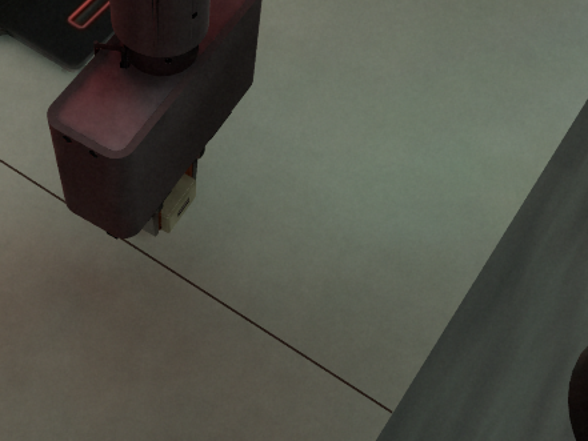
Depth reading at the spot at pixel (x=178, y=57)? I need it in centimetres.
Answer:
47 centimeters
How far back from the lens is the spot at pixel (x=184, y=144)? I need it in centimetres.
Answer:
52 centimeters
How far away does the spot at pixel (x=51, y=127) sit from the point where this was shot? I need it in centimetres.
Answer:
46 centimeters
